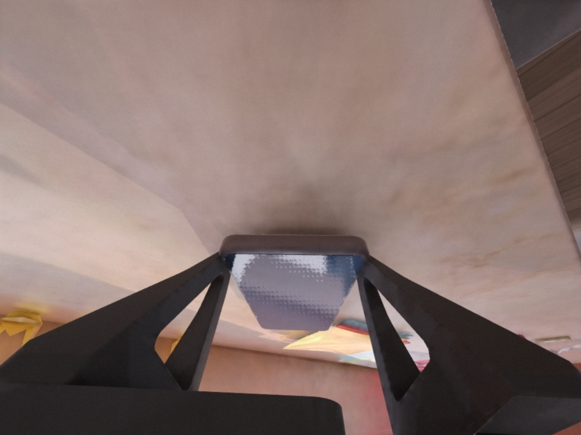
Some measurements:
the smartphone at (295, 289) to the yellow paper sheet at (343, 337) straight line: 20 centimetres
depth of the point at (394, 137): 7 centimetres
distance from camera to the smartphone at (295, 289): 13 centimetres
the yellow paper sheet at (343, 337) observed depth: 27 centimetres
